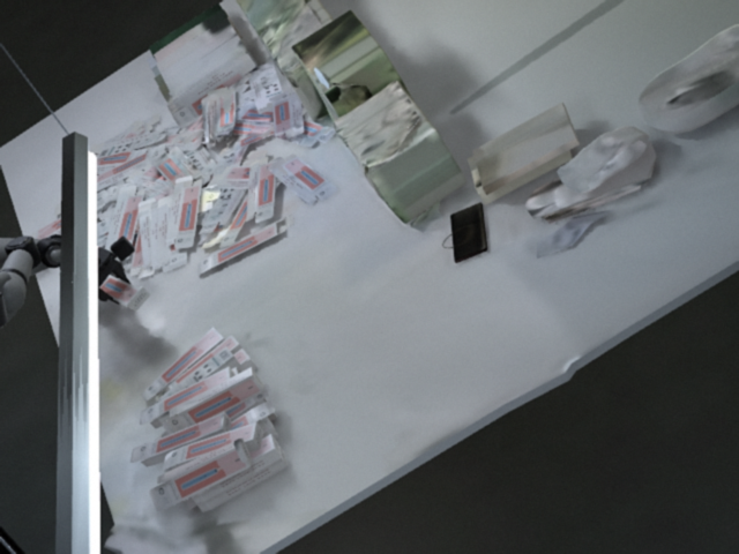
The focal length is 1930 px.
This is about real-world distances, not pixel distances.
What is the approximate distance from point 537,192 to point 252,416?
738mm

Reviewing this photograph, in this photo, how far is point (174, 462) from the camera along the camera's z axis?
12.226 ft

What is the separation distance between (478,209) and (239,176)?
78.1 cm

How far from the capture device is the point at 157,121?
501.7 centimetres

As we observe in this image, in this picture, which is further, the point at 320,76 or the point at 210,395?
the point at 320,76

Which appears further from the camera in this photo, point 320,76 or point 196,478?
point 320,76

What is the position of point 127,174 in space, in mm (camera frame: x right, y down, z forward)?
(-607, -256, 4833)

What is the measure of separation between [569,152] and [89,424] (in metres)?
1.79

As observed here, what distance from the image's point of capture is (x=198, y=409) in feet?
12.48

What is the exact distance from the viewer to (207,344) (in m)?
4.08

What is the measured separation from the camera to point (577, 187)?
3813 millimetres

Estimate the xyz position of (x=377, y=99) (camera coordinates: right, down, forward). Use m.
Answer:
(0.016, -0.389, 4.227)

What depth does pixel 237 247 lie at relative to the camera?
4344mm

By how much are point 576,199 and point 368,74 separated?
26.35 inches

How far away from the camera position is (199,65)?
4979 mm

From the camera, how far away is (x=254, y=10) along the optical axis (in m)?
4.86

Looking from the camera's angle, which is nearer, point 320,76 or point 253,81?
point 320,76
